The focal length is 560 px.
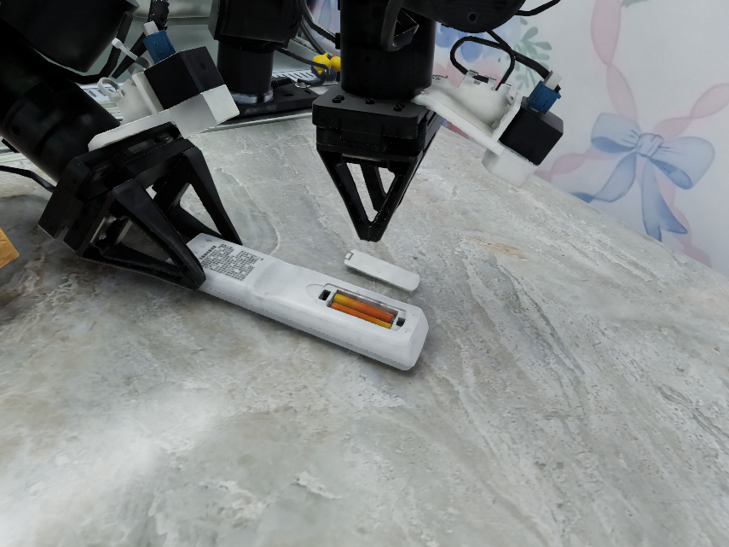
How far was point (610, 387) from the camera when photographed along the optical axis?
0.406 meters

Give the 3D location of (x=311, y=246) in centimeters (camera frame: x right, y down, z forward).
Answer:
(-4.4, -2.3, 47.0)

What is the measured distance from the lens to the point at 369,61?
0.329 m

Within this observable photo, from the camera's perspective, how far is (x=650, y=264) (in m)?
0.577

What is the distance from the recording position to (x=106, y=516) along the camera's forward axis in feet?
0.858

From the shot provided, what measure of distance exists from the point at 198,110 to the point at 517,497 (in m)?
0.287

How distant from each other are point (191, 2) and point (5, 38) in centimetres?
59.9

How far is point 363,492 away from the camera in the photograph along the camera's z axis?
0.297 metres

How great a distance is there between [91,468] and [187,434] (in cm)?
4.6

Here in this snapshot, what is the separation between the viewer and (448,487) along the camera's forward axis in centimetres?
31.0

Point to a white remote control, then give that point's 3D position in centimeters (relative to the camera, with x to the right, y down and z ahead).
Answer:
(310, 290), at (-3.7, 1.2, 39.1)

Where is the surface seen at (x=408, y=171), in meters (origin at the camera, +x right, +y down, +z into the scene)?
(0.028, -0.063, 0.348)

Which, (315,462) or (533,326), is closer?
(315,462)

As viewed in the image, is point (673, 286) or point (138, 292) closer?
point (138, 292)

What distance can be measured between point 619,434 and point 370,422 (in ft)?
0.556

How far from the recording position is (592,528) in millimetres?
308

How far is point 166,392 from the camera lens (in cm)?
32.2

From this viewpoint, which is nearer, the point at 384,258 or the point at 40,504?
the point at 40,504
